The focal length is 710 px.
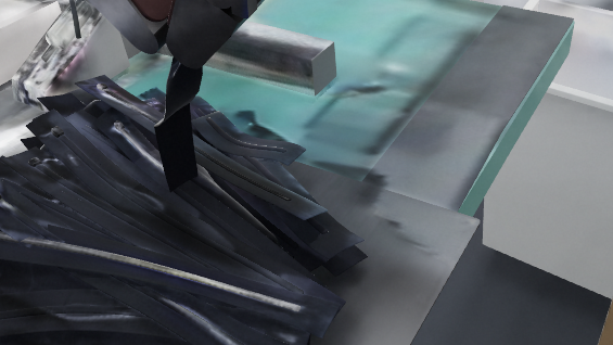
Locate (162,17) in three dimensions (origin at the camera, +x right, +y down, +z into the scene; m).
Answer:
(-0.067, -0.072, 0.328)

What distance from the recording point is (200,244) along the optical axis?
0.46 m

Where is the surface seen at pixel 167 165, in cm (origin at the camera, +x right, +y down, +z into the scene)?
(-8.4, -0.5, 43.4)

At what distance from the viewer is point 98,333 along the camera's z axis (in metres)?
0.44

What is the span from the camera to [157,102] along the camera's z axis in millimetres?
645

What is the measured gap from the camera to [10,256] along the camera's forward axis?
1.490 feet

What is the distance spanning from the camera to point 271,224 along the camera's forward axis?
20.20 inches

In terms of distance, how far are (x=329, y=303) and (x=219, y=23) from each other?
20.2 centimetres

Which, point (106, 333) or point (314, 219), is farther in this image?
point (314, 219)

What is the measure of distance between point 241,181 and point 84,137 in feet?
0.45

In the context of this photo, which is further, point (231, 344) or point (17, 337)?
point (17, 337)

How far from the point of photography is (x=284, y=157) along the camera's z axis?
554 millimetres

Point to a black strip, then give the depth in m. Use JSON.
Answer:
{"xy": [165, 162], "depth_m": 0.430}

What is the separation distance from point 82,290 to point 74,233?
0.131 ft

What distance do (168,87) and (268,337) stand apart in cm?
15.8

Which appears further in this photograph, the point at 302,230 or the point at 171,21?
the point at 302,230

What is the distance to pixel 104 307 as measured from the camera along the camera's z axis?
434 mm

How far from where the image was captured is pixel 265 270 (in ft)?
1.47
